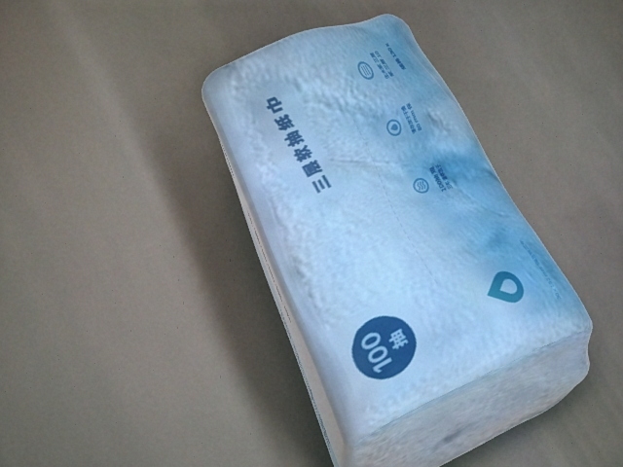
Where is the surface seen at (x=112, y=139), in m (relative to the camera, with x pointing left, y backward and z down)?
(0.085, -0.524, -0.040)

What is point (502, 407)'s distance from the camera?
437 millimetres

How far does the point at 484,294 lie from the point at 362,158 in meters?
0.065

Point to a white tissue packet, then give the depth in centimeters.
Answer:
(400, 358), 40.2 centimeters

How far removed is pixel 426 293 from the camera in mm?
408

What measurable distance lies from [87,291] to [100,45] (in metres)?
0.117

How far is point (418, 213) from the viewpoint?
421 millimetres

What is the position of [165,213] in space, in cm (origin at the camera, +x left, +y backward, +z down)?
(6.0, -50.9, -0.8)

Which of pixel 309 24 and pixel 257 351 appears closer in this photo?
pixel 257 351

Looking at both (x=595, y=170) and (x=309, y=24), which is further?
(x=309, y=24)

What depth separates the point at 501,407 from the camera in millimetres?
436

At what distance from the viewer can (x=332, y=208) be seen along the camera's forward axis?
424mm

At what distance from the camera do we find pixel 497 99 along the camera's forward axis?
20.55 inches

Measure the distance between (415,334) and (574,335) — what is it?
5.4cm

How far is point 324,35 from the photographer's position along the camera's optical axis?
1.476 ft

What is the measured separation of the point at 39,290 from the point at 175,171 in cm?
7.5

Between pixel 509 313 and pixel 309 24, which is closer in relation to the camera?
pixel 509 313

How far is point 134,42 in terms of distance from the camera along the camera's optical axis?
0.544m
